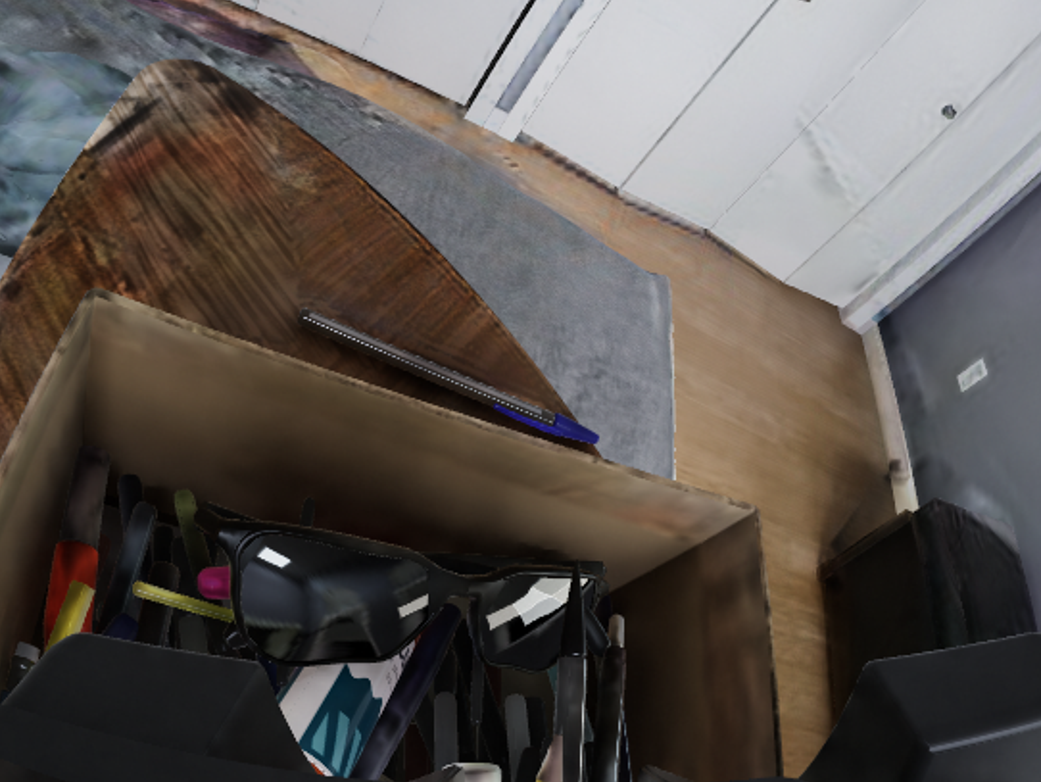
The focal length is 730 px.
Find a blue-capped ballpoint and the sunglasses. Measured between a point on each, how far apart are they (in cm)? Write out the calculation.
Blue-capped ballpoint: pixel (508, 402), depth ≈ 32.2 cm
Sunglasses: pixel (319, 611), depth ≈ 16.5 cm
Offset in the image plane ≈ 5.5 cm
Depth offset = 32.2 − 16.5 = 15.7 cm
Total distance = √(offset in the image plane² + depth offset²) = √(5.5² + 15.7²) = 16.6 cm
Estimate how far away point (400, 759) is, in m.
0.211
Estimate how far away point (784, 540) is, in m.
1.830
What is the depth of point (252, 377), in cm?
16.5
